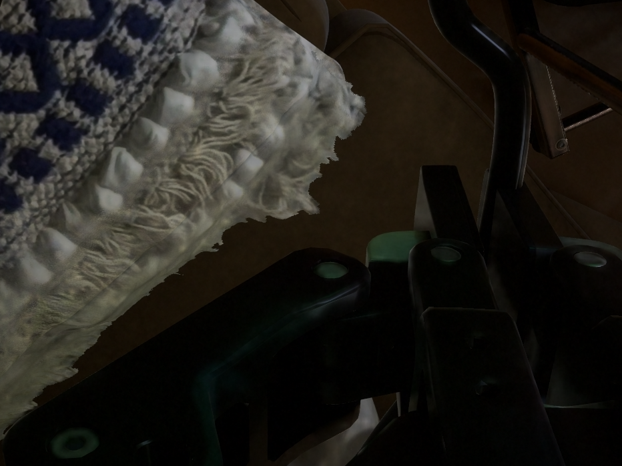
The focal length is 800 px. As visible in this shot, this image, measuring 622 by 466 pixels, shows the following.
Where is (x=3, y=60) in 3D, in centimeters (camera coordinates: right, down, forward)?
(-13.8, -7.8, 36.0)

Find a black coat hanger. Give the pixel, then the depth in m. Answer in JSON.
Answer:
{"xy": [506, 135], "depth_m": 0.149}

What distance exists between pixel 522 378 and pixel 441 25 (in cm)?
7.4

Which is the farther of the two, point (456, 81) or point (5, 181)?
point (456, 81)

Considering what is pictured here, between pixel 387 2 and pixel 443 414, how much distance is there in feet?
3.198

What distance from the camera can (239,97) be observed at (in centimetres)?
39.3

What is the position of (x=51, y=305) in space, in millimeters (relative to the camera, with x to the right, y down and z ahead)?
(-139, 39, 430)

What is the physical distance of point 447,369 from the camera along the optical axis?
0.091m

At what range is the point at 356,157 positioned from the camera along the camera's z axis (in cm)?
57.7

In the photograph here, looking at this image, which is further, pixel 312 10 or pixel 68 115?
pixel 312 10

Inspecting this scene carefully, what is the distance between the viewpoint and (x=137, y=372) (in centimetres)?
9.5

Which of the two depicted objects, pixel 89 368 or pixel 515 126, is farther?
pixel 89 368

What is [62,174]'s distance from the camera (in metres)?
0.387

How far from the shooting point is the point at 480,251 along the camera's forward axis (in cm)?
13.2

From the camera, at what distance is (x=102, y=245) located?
414 mm

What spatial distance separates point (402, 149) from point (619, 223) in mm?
747

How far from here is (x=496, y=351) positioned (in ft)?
0.309

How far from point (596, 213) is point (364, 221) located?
0.709 meters
